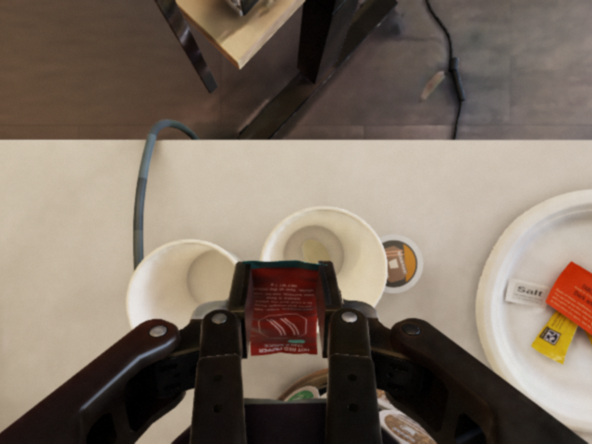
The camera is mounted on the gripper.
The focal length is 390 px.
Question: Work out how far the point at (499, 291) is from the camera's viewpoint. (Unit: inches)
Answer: About 14.7 in.

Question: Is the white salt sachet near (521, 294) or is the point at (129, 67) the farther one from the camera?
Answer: The point at (129, 67), it's more distant.

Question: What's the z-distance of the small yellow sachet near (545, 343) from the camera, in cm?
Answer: About 38.4 cm.

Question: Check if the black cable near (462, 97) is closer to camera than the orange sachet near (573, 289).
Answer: no

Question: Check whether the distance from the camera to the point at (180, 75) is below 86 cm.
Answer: no

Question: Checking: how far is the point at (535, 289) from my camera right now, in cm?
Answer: Roughly 38.6 cm.

